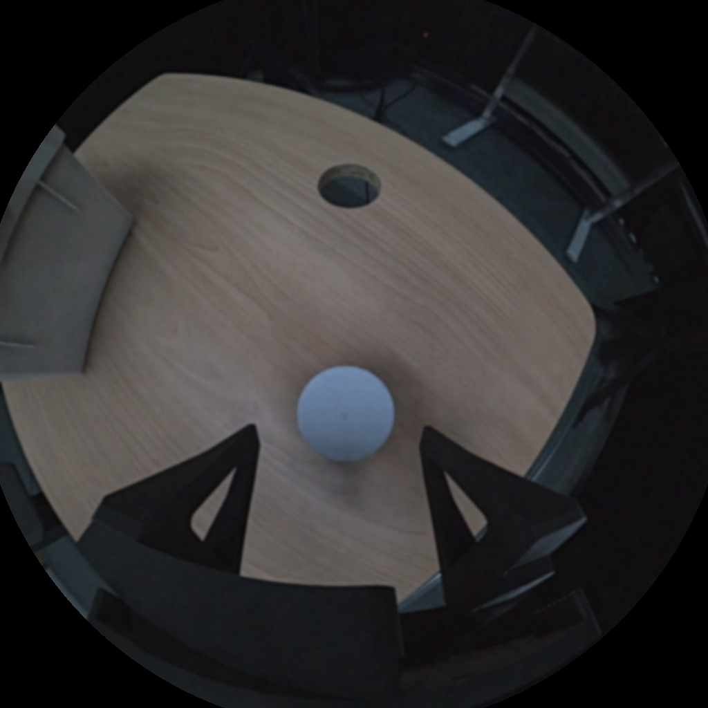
- Report the depth value at the point at (339, 228). Give it in metres. Number only.
= 0.165
- Is the point at (341, 131) in excess of 0.1 meters from the lens?
= yes
- The point at (173, 309) is how far from the camera? Give it in metres. Number only.
= 0.155
- Q: distance between the point at (178, 321) and the point at (173, 309)? Give it in metres. Number only.
= 0.011
- Depth to the point at (178, 321), please. Give it in metres. Number only.
= 0.155
